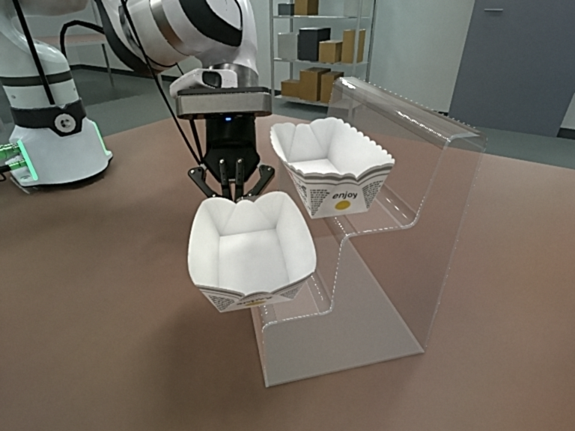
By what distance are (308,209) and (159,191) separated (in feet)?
1.590

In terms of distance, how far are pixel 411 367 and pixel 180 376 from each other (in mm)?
229

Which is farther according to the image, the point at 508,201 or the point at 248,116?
the point at 508,201

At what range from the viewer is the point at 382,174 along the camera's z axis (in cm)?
25.6

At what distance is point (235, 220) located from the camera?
0.384m

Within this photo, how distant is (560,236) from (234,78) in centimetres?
55.5

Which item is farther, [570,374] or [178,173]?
[178,173]

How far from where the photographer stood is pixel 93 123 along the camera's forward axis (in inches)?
28.51

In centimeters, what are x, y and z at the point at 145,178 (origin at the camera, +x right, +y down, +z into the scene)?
(-30.1, -7.9, 72.8)

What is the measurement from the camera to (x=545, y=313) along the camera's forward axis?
40.5 cm

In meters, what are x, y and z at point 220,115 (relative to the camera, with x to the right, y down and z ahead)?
(-0.090, -0.134, 0.460)

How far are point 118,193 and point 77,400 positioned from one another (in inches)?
17.11

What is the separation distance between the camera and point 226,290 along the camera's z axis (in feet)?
0.845

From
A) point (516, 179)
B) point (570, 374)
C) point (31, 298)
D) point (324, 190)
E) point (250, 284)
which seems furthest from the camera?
point (516, 179)

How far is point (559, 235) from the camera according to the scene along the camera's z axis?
1.781 feet

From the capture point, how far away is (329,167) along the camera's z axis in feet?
1.140

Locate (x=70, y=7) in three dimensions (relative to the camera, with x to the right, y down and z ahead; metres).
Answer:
(-0.379, -0.362, 0.599)

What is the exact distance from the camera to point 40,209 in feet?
2.023

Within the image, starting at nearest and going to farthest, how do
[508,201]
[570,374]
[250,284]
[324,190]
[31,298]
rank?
[324,190], [250,284], [570,374], [31,298], [508,201]

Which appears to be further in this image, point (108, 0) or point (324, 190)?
point (108, 0)

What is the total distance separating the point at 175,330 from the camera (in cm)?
38.6

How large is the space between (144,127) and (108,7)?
0.612 meters

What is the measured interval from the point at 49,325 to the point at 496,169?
85.4 cm
